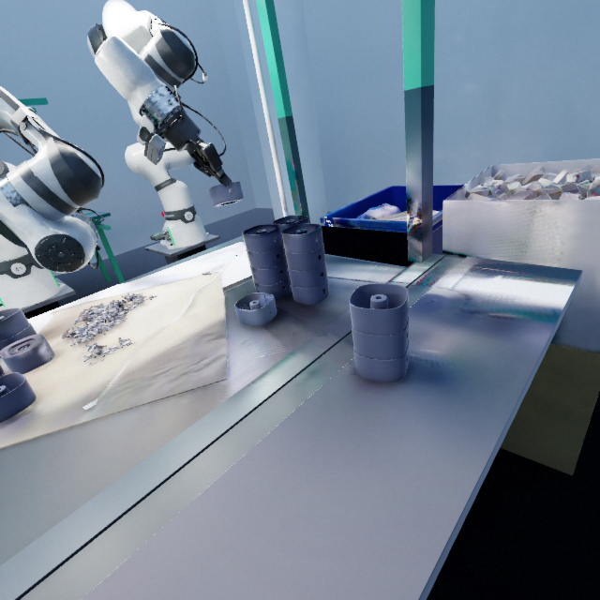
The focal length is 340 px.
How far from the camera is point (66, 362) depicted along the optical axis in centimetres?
71.9

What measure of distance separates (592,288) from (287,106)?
962 millimetres

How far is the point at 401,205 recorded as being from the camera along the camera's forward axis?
63.13 inches

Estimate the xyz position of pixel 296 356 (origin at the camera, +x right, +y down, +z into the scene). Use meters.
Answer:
(-0.006, 0.102, 0.609)

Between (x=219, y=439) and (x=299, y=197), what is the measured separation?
0.859 meters

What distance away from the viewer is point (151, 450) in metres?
0.479

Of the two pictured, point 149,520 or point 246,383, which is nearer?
point 149,520

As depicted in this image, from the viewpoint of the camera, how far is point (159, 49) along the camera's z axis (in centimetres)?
74.5

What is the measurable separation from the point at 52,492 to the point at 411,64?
0.966 metres

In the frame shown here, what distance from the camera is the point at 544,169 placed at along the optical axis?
117.6 centimetres

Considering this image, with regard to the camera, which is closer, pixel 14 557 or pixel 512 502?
pixel 14 557

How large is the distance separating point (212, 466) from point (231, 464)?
0.97 inches

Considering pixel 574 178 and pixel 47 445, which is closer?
pixel 47 445

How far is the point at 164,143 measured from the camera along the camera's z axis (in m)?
0.722

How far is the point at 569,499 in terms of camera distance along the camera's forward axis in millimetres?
1021

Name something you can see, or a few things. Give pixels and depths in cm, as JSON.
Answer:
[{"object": "white rod", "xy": [282, 192], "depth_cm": 116.6}, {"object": "blue-grey plastic housing", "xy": [216, 196], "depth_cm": 84.8}, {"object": "grey-purple housing", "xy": [37, 353], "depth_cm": 70.2}, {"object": "white sheet", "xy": [209, 263], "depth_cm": 115.6}]

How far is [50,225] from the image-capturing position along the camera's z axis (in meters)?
0.556

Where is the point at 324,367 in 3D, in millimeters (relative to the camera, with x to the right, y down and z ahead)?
(42, 115, 573)
